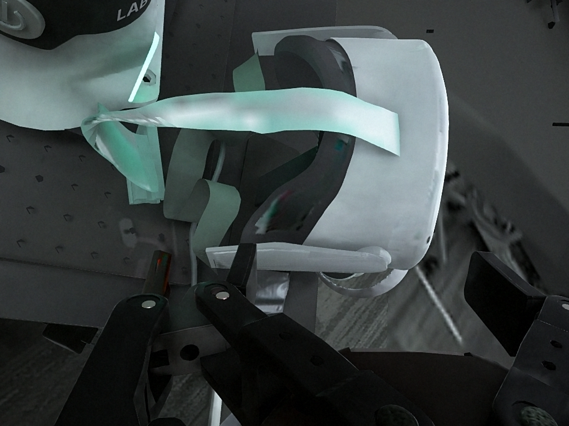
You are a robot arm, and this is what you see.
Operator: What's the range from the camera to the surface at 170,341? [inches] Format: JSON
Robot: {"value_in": 4.2}
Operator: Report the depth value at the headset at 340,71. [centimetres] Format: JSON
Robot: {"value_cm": 25.7}
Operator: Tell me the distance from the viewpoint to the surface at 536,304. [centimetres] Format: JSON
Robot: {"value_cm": 11.9}
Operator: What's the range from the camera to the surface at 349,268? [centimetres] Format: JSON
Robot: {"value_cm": 25.2}
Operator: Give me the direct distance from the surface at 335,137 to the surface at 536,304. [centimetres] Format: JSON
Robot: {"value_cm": 15.0}
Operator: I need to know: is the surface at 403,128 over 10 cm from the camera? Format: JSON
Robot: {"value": true}
